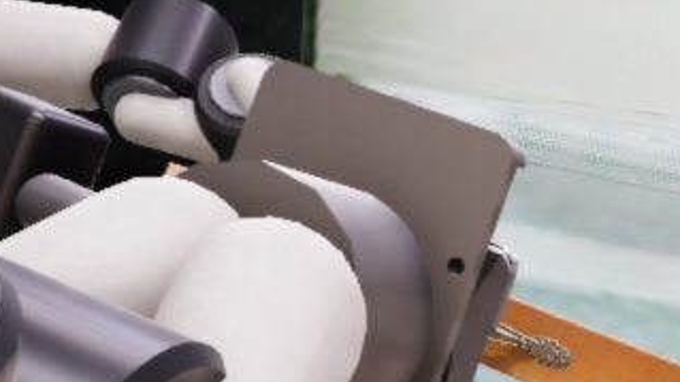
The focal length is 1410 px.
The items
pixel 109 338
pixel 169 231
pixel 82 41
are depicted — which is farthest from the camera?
pixel 82 41

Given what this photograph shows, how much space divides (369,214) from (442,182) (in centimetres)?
2.5

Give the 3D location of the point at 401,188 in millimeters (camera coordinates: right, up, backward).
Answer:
(14, 0, -320)

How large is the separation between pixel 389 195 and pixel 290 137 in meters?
0.028

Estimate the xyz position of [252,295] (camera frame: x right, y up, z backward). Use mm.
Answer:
(-15, -18, -249)

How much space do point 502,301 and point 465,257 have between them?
2.9 centimetres

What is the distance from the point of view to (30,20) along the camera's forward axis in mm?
759

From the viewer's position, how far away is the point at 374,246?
11.29 inches

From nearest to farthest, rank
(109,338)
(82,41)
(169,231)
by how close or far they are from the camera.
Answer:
(109,338) → (169,231) → (82,41)

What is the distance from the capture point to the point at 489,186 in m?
0.313

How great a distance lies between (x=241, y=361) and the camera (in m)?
0.238

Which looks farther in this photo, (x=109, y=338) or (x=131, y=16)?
(x=131, y=16)

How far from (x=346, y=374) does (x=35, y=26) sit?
0.536 metres

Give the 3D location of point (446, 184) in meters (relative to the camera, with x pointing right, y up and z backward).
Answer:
(0.024, 0.001, -0.316)

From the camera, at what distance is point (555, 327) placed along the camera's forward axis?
1.341 feet

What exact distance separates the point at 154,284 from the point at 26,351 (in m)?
0.047

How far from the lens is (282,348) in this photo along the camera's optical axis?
0.797ft

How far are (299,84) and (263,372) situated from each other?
109mm

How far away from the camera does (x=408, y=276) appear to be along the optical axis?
30.2cm

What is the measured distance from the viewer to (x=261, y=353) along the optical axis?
240 mm

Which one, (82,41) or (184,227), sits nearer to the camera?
(184,227)

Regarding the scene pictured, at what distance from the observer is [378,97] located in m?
0.325
